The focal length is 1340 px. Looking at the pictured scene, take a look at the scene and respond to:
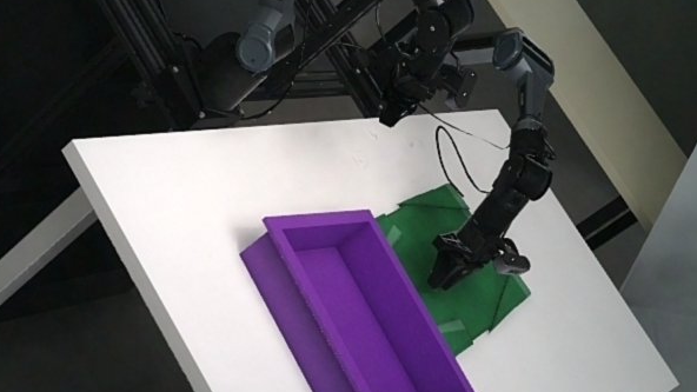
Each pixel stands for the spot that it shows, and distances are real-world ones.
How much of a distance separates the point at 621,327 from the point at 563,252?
0.192 m

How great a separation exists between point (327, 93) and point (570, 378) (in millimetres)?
692

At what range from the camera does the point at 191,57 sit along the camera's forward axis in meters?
2.076

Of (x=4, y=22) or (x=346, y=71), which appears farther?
(x=346, y=71)

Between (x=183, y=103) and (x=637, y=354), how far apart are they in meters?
1.214

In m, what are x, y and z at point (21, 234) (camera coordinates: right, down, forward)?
(-0.606, 0.072, 2.460)

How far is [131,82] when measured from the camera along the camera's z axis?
2393 millimetres

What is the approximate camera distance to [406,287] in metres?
2.056

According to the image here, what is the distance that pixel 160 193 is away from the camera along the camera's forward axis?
1864 mm

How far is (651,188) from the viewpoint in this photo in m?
3.517

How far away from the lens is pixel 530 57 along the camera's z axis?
2.255m

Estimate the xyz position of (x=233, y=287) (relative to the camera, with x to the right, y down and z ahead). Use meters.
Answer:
(-0.160, 0.128, 1.864)

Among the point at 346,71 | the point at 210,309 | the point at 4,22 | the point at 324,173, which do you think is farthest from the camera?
the point at 346,71

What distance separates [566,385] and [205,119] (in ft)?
2.865

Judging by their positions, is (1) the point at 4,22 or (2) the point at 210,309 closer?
(2) the point at 210,309

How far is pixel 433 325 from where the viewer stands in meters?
2.050

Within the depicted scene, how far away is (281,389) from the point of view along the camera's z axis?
181.3cm
